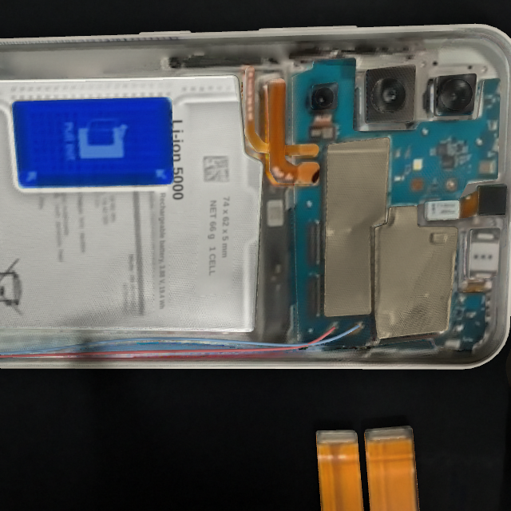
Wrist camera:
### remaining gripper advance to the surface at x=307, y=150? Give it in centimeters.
About 4.0 cm, forward only.

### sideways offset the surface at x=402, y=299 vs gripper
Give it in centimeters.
Just about 3.5 cm to the right.

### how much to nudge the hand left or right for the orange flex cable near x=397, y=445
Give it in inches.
Maybe 1.4 in to the right.

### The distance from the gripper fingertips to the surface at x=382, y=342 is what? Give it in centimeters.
approx 4.3 cm

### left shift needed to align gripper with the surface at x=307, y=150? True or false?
False

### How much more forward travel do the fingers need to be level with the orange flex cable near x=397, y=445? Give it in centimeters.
Something like 1.1 cm.

